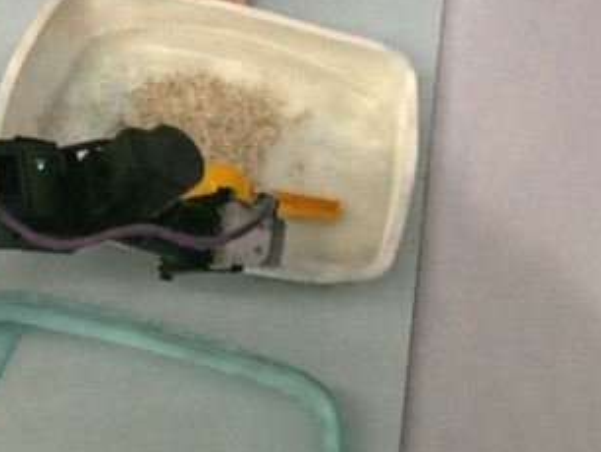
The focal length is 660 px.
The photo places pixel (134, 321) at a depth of 0.738 m.
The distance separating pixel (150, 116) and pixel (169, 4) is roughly 0.140 m.
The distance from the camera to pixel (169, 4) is 0.825 m.
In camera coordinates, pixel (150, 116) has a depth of 0.836 m.
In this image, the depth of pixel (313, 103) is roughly 0.888 m.
